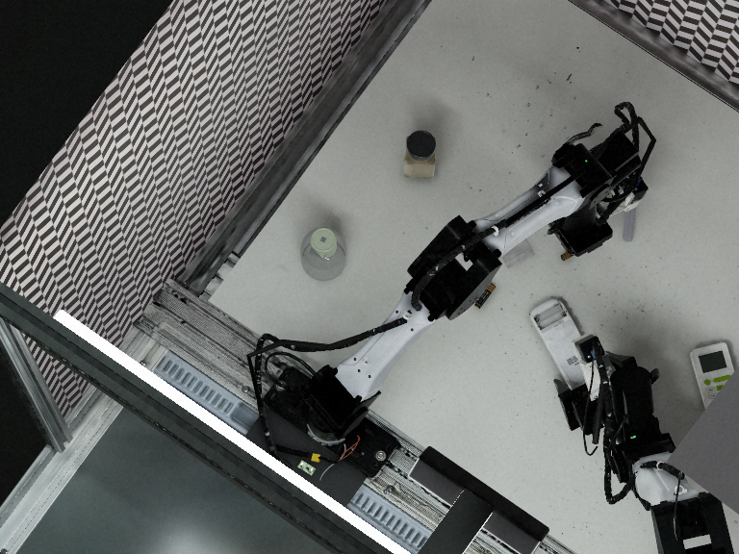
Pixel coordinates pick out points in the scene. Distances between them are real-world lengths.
Q1. Point (x=357, y=347) is how far from point (x=573, y=5)? No need to be exact. Answer in a sentence.
A1. As the crow flies, point (x=573, y=5) to point (x=357, y=347) is 0.6 metres.

Q2. Depth reading at the black lidded jar at (x=425, y=171)? No need to be exact. Answer in a sentence.
A2. In camera coordinates, the black lidded jar at (x=425, y=171) has a depth of 3.9 metres.

Q3. The black lidded jar at (x=425, y=171) and point (x=114, y=410): distance? No need to be exact. Answer in a sentence.
A3. The Euclidean distance from the black lidded jar at (x=425, y=171) to point (x=114, y=410) measures 0.6 metres.

Q4. distance camera point (x=357, y=347)
No need to be exact. Answer in a sentence.
A4. The picture puts point (x=357, y=347) at a depth of 3.9 metres.

